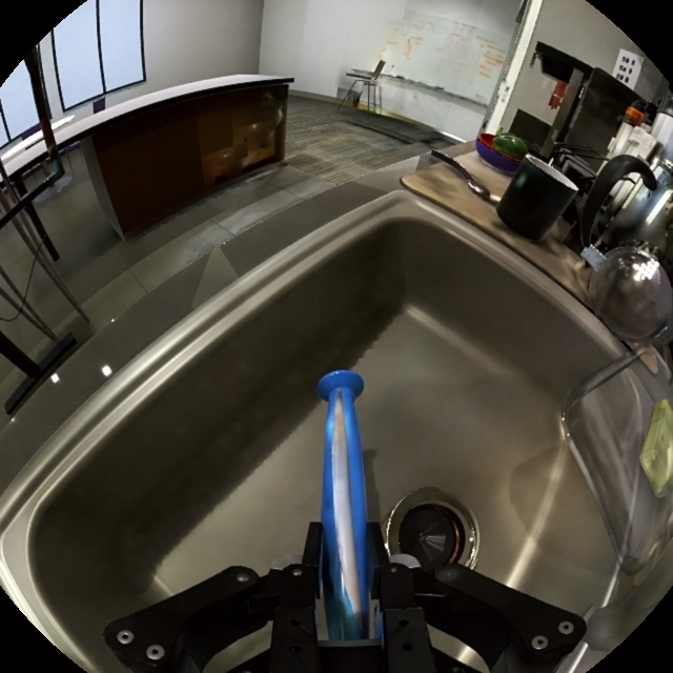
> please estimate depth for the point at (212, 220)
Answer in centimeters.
160.5 cm
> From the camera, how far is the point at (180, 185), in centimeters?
146.7 cm
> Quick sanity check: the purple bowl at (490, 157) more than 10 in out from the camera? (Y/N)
Y
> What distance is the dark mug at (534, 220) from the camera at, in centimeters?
28.7 cm
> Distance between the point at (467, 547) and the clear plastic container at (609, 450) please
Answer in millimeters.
173 mm
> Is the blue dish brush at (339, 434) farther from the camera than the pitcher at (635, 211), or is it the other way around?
the pitcher
